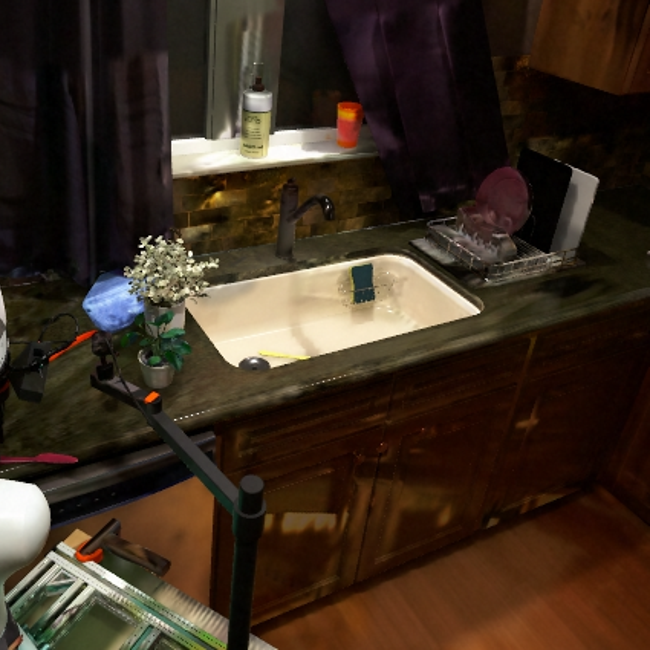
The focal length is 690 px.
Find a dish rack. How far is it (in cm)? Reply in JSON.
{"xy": [516, 260], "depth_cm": 193.6}
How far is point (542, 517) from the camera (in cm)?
238.7
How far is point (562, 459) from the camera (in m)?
2.194
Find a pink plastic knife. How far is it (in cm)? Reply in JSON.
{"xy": [48, 458], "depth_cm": 125.0}
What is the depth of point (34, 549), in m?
0.819
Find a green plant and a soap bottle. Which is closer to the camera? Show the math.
Green plant: at (162, 366), depth: about 142.7 cm
Soap bottle: at (260, 127), depth: about 189.5 cm
Comparison: 142.7 < 189.5
Closer to the camera: green plant
